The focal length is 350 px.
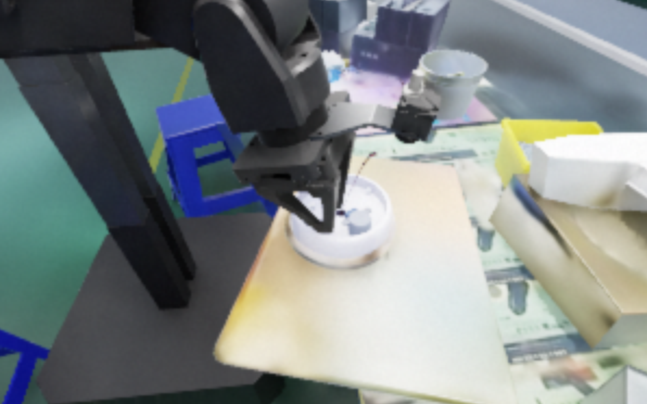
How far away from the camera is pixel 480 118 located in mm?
705

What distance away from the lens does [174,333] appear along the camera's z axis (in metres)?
0.968

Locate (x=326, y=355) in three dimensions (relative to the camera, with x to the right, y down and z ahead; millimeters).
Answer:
(2, 125, 287)

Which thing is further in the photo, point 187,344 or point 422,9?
point 187,344

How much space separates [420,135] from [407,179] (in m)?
0.223

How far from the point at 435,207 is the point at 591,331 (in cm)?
19.7

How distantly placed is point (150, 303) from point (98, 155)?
54.8 cm

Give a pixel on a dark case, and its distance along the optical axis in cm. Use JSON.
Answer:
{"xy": [396, 27], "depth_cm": 77.0}

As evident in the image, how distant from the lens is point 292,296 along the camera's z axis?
0.328 metres

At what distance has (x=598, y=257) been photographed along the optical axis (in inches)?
13.63

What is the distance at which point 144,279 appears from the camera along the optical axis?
0.917 meters

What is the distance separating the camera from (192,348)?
0.936m

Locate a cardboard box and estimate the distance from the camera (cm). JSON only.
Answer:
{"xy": [569, 255], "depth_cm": 35.9}

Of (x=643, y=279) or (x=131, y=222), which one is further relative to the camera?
(x=131, y=222)

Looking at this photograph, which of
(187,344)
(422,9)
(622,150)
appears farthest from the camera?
(187,344)

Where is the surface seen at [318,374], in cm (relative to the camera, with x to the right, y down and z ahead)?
(-0.5, 13.6, 27.7)

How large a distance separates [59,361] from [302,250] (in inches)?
37.36

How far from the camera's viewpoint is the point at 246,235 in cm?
122.3

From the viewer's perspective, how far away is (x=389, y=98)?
77.2 cm
